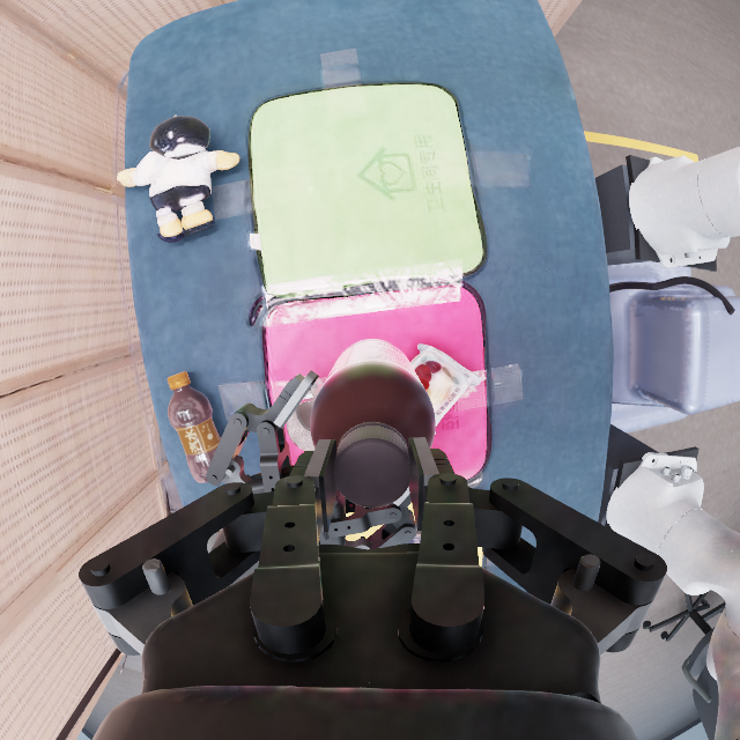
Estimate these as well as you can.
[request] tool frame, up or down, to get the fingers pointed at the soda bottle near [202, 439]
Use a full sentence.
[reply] For pointing at the soda bottle near [202, 439], the required vertical shift in the gripper's own frame is down.
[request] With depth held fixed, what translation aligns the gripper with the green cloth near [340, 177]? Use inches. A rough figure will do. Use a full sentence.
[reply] Along its own axes, the gripper should go toward the green cloth near [340, 177] by 2 inches to the left and 9 inches up.
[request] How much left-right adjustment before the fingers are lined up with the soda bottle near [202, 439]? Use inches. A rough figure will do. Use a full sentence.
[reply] The side offset from the fingertips to the soda bottle near [202, 439] works out to 9 inches to the left.
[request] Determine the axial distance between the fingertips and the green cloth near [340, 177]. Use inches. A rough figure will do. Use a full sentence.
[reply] In the pointing direction, the distance still to close between the jaws and the green cloth near [340, 177] is 14 inches.
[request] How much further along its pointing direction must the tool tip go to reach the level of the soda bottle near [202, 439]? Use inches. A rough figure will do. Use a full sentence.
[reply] The forward distance from the fingertips along the gripper's axis to the soda bottle near [202, 439] is 12 inches.
